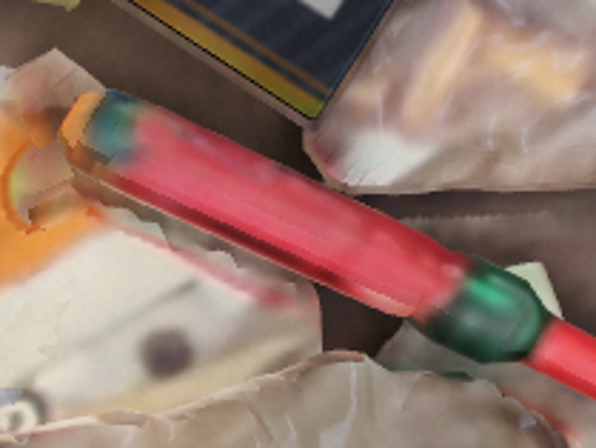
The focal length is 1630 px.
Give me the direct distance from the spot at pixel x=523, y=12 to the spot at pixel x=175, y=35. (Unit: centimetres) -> 6.5
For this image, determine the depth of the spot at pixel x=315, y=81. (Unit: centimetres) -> 27.6
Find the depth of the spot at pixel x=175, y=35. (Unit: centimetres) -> 28.5
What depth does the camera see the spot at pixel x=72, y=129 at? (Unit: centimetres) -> 29.2
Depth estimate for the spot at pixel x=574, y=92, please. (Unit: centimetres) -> 30.3
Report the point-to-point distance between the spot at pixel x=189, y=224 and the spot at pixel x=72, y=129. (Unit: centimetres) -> 2.7
